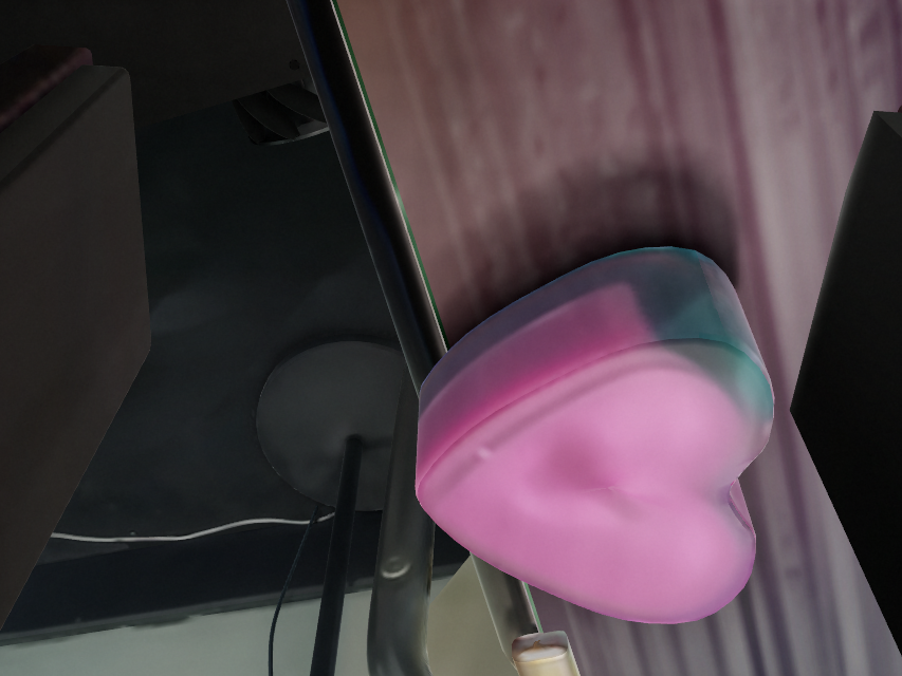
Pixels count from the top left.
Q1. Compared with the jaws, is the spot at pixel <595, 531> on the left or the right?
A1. Right.

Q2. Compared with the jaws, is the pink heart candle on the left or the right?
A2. Right.

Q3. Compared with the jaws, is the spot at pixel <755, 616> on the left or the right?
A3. Right.

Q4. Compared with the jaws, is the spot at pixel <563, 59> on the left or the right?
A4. Right.

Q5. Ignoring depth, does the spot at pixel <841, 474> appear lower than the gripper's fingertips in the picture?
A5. Yes.

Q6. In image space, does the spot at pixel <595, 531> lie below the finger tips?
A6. Yes.

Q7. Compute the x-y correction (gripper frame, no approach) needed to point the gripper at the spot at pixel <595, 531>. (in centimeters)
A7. 1.7 cm to the right; 5.6 cm down.

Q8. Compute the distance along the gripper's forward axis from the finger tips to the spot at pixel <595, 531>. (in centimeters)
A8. Around 3.4 cm.

